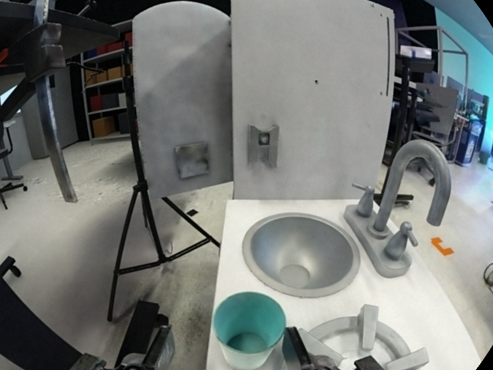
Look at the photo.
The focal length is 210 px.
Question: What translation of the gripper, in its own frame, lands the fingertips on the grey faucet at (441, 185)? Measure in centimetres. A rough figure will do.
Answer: right 21 centimetres, up 9 centimetres and forward 2 centimetres

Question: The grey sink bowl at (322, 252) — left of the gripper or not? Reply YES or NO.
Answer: NO

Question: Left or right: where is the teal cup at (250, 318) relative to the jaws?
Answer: right

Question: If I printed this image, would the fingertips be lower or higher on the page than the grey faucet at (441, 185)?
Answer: lower

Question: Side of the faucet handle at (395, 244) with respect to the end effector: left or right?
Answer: right

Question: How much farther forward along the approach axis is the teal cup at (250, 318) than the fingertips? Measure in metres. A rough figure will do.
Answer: 0.03 metres

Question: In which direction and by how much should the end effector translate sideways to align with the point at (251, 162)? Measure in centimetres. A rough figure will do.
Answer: right 3 centimetres

